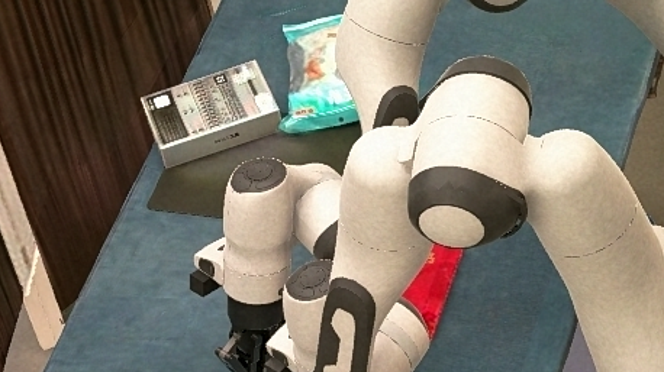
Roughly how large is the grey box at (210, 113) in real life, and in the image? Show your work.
Real size ≈ 19.0 cm
Endpoints: (152, 133), (272, 94)
Size in pixels = √((272 - 152)² + (133 - 94)²) = 126 px
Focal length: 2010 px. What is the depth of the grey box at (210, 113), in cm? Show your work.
Distance = focal length · real size / size in pixels = 2010 · 19.0 / 126 = 303.1 cm
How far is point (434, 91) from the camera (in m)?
2.109
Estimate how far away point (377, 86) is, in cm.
244.3
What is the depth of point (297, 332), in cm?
241.5
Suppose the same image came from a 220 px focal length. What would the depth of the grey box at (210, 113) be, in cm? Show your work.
Distance = focal length · real size / size in pixels = 220 · 19.0 / 126 = 33.2 cm
